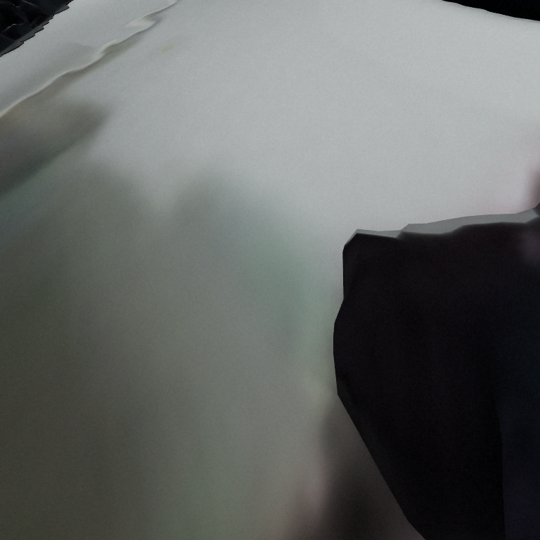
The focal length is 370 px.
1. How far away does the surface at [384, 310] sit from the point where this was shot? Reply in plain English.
The range from the camera to the surface at [384, 310] is 4.8 inches.
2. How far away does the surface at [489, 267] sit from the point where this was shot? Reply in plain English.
The range from the camera to the surface at [489, 267] is 4.8 inches.
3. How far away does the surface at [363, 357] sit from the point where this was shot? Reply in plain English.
The range from the camera to the surface at [363, 357] is 4.5 inches.
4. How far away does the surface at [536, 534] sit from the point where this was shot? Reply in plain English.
The range from the camera to the surface at [536, 534] is 3.0 inches.
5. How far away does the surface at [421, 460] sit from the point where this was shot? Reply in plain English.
The range from the camera to the surface at [421, 460] is 4.0 inches.
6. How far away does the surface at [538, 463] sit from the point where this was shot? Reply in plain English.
The range from the camera to the surface at [538, 463] is 3.3 inches.
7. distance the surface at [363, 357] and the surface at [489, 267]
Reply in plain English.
The direct distance between the surface at [363, 357] and the surface at [489, 267] works out to 2.1 inches.
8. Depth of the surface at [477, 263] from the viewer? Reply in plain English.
Looking through the camera, the surface at [477, 263] is about 4.9 inches away.
